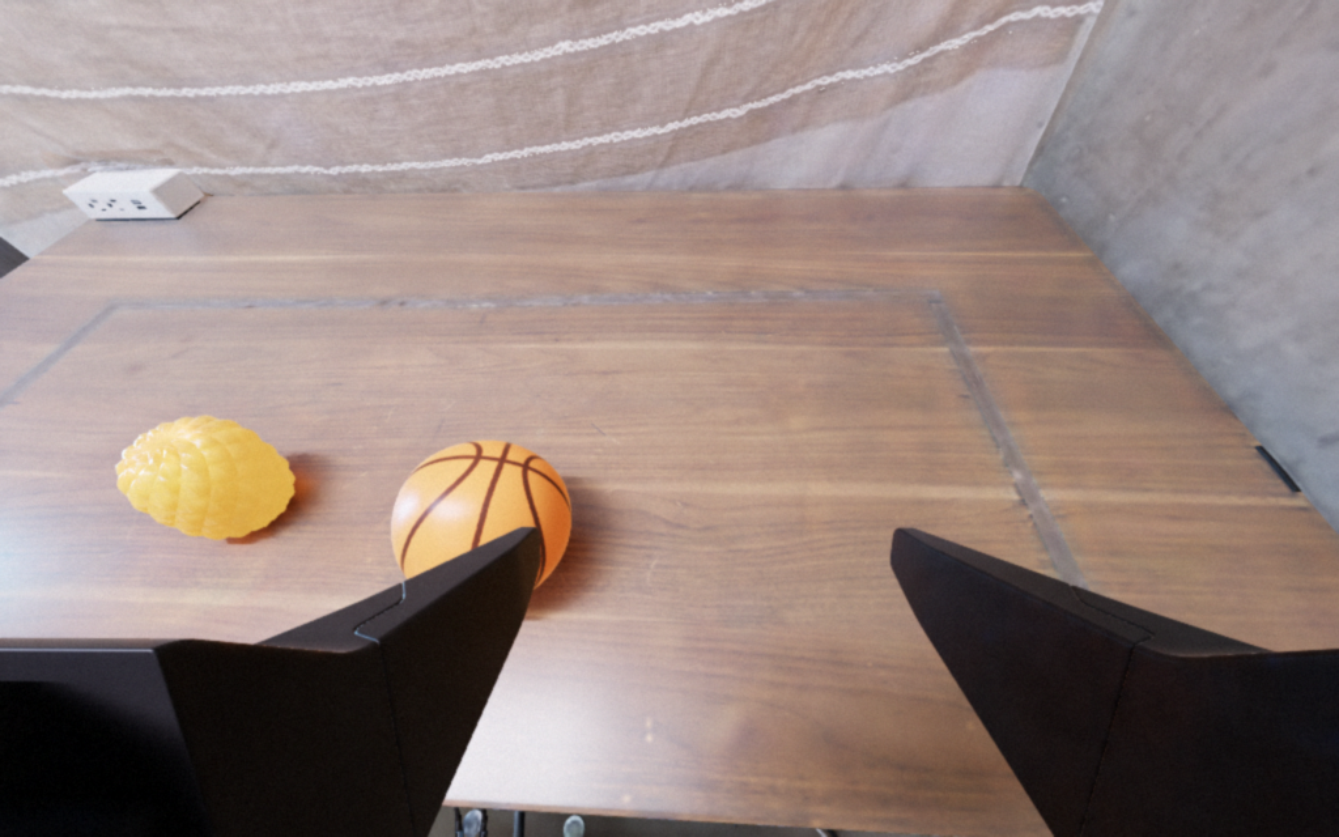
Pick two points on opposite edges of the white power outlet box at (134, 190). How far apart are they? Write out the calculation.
True size ≈ 8.0 cm
Opposite edges: (134, 170), (134, 221)
Size in pixels = 221 − 170 = 51 px
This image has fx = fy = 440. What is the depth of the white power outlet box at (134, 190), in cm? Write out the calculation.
Distance from the camera = focal length × true size / size in pixels = 440 × 8.0 / 51 = 69.0 cm
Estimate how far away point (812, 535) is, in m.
0.362
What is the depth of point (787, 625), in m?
0.323
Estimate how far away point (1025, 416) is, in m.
0.423
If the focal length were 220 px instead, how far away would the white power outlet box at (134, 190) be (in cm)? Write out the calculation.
Distance from the camera = focal length × true size / size in pixels = 220 × 8.0 / 51 = 34.5 cm
